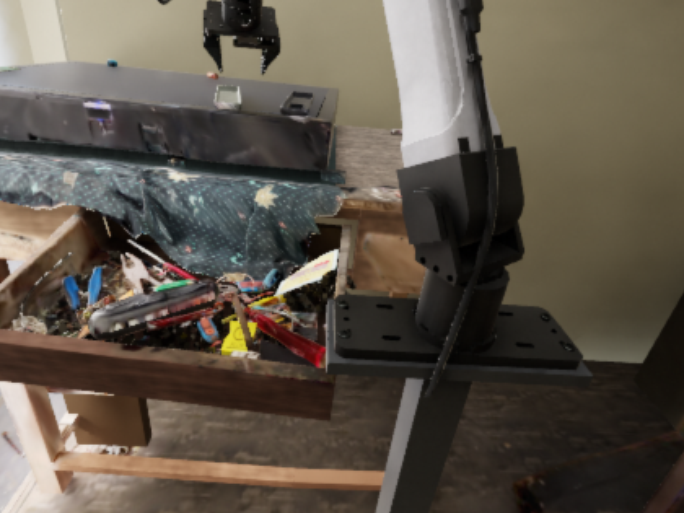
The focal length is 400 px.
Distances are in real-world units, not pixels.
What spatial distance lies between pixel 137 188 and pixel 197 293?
22.2cm

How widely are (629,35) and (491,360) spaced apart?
50.44 inches

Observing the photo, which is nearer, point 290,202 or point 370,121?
point 290,202

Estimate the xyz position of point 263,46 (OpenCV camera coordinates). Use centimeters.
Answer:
(-12.1, -32.3, 58.3)

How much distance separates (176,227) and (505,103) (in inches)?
40.57

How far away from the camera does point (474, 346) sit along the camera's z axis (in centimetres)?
31.0

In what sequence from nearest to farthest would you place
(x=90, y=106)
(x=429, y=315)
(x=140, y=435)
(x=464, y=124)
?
(x=464, y=124), (x=429, y=315), (x=90, y=106), (x=140, y=435)

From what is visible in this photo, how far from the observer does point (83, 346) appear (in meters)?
0.48

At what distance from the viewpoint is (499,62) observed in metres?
1.13

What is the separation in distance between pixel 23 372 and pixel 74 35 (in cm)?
100.3

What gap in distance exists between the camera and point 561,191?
1343mm

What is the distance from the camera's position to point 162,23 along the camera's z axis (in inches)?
41.42

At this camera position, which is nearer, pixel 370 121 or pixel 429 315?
pixel 429 315

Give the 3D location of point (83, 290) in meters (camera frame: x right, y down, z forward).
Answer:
(-0.412, 0.051, 0.636)

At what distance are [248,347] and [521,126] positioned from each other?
111.5 centimetres

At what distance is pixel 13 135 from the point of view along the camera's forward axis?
67.3 cm

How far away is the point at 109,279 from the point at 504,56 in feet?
3.79

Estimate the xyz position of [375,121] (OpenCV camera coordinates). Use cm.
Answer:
(10.3, -42.5, 120.5)

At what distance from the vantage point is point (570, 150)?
4.171ft

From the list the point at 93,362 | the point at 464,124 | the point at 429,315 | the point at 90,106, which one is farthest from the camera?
the point at 90,106

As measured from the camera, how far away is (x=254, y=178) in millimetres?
675

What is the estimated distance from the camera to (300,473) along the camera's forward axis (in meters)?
1.06

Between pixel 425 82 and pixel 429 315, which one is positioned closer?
pixel 425 82
